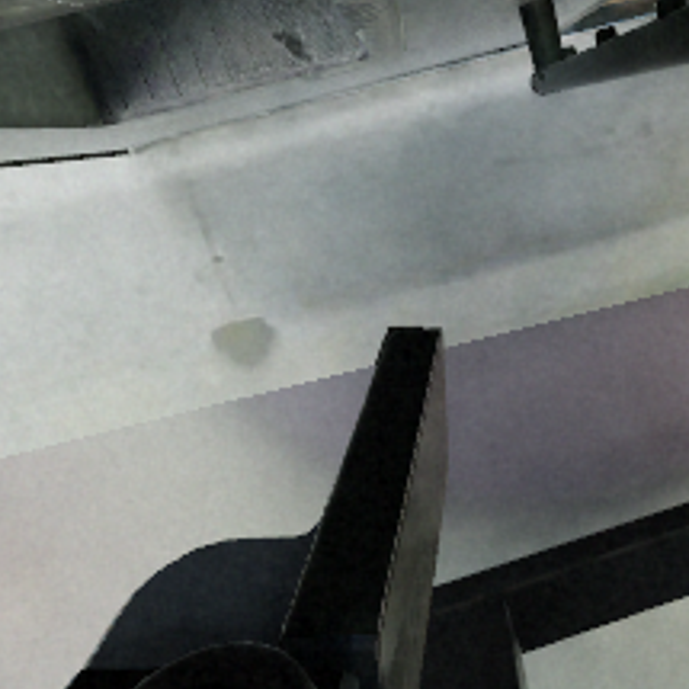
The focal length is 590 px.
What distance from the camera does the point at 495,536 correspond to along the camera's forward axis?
23.77 inches

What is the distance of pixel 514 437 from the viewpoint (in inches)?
22.14

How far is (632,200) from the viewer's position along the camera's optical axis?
0.46 m

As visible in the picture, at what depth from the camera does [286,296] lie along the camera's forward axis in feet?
1.77

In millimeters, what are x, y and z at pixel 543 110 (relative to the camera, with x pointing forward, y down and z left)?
(447, -202, -171)

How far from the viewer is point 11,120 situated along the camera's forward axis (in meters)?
0.16

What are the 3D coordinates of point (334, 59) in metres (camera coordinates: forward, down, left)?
(0.182, -0.092, 0.000)

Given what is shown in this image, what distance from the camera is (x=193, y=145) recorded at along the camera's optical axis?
502 millimetres

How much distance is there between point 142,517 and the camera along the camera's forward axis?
633mm

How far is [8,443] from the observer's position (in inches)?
24.37

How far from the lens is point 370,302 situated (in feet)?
1.74
